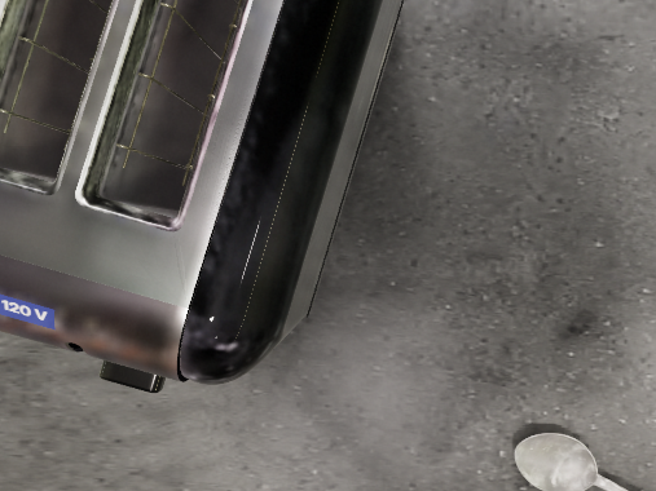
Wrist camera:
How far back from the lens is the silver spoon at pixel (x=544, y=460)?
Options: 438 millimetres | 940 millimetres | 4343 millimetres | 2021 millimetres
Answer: 438 millimetres
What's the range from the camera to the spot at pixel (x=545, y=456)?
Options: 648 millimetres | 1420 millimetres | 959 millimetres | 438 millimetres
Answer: 438 millimetres
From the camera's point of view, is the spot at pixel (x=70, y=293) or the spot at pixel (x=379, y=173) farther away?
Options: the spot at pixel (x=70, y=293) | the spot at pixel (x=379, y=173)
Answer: the spot at pixel (x=379, y=173)
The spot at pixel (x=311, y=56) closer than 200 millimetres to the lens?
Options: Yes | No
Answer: No
